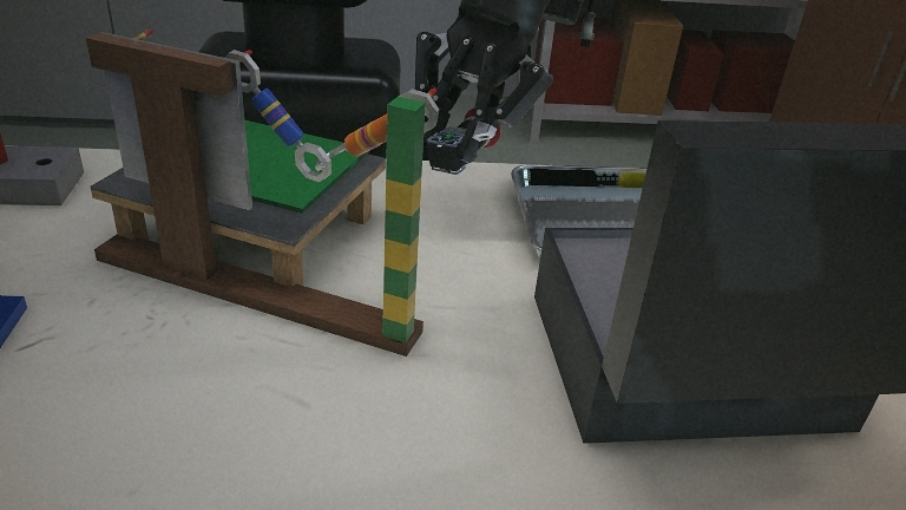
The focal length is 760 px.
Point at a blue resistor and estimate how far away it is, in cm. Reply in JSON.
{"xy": [266, 97], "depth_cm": 56.0}
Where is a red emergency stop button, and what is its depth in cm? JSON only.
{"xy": [442, 150], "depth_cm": 68.8}
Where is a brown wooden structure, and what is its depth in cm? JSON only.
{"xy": [181, 157], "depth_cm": 57.5}
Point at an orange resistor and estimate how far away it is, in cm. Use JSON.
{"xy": [369, 132], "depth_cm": 53.6}
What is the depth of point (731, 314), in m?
0.43
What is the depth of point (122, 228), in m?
0.68
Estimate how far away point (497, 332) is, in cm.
62.4
